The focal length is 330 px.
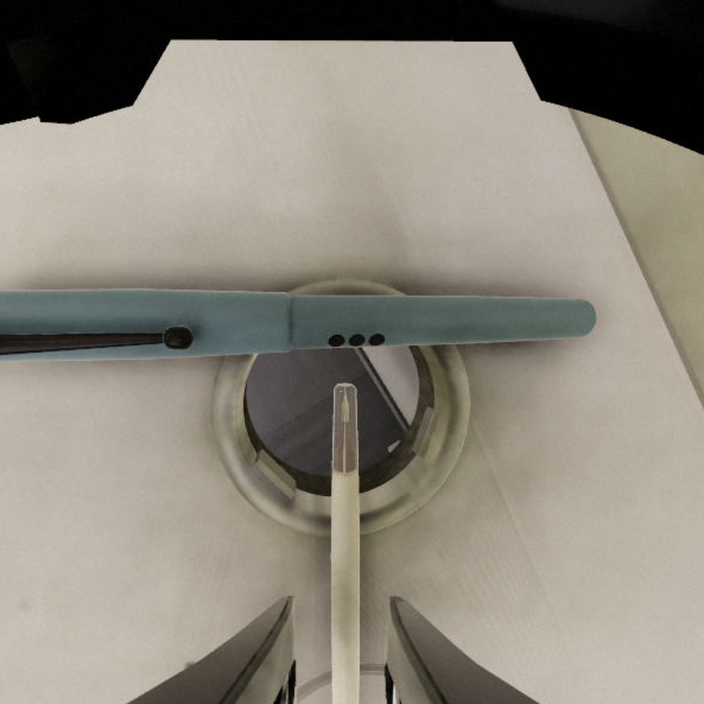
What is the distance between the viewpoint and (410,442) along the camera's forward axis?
0.376 ft

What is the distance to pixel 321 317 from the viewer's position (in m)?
0.071

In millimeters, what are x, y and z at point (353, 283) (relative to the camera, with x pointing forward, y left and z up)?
(86, 0, 18)

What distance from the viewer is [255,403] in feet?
2.704

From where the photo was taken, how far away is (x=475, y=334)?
0.262 feet

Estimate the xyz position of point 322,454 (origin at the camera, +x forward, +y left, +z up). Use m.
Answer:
(0.864, 0.077, -0.262)

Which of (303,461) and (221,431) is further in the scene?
(303,461)

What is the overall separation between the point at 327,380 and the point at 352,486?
2.530 feet

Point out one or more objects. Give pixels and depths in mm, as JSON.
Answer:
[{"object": "beige cable hole grommet", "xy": [254, 486], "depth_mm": 86}, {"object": "blue pen", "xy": [336, 318], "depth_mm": 72}, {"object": "white pen", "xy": [344, 635], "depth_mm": 85}]

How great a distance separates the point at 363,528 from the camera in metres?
0.092

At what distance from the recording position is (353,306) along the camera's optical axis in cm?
7.3

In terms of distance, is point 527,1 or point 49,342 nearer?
point 527,1

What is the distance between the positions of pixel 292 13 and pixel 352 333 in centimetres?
5.9

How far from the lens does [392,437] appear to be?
89.2 centimetres

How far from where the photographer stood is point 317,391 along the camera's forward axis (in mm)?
847

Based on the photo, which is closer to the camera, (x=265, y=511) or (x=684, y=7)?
(x=684, y=7)

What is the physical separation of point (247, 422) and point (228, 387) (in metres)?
0.027
